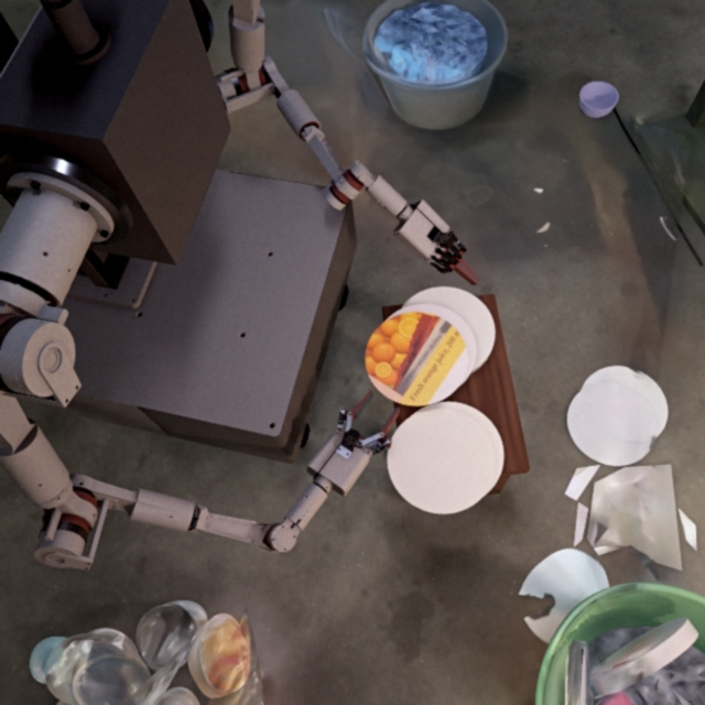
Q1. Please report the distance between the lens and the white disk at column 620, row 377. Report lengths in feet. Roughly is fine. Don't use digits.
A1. five feet

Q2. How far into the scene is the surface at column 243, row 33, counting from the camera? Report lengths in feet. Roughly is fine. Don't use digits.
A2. four feet

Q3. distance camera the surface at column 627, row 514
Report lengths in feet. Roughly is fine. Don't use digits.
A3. five feet

